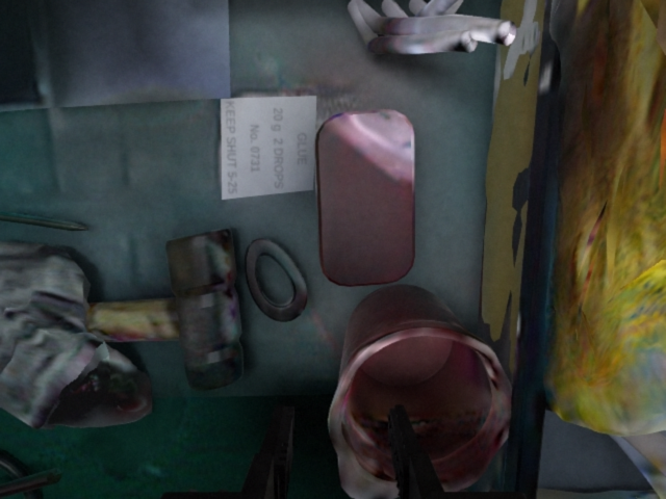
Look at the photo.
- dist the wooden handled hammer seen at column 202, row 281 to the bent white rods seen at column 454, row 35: 15.3 cm
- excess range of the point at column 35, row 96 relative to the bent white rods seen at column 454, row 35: 7.1 cm
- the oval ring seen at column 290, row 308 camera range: 24.6 cm
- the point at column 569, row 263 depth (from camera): 15.1 cm
